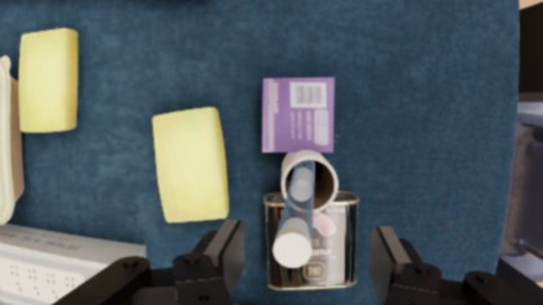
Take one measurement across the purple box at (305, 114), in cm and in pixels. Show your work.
Real span ≈ 6.5 cm
Edges: (262, 114), (333, 114)
Span in the image = 333 - 262 = 71 px
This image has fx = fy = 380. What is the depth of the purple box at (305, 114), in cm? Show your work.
Depth = focal length × real span / span in the image = 380 × 6.5 / 71 = 34.8 cm
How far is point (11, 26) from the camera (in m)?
0.329
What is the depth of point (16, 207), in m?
0.372
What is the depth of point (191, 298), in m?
0.081
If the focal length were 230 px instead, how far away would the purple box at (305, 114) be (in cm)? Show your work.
Depth = focal length × real span / span in the image = 230 × 6.5 / 71 = 21.1 cm
